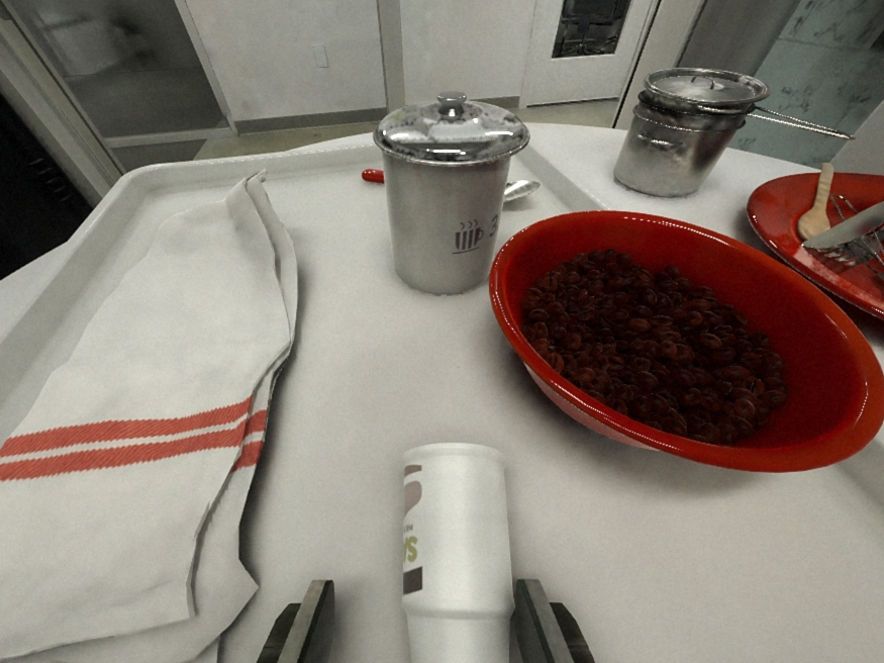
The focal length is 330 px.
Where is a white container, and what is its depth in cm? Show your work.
Location: (447, 530)
Edge pixels: (403, 573), (510, 572)
Size in pixels = √((510 - 403)² + (573 - 572)²) = 107 px
True size ≈ 3.7 cm
Depth = focal length × true size / size in pixels = 330 × 3.7 / 107 = 11.4 cm
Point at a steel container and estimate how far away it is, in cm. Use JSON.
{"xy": [650, 157], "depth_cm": 32.4}
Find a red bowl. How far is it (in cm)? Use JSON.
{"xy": [847, 408], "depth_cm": 12.4}
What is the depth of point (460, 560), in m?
0.105
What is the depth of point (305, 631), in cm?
8.8
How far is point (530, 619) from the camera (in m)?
0.092
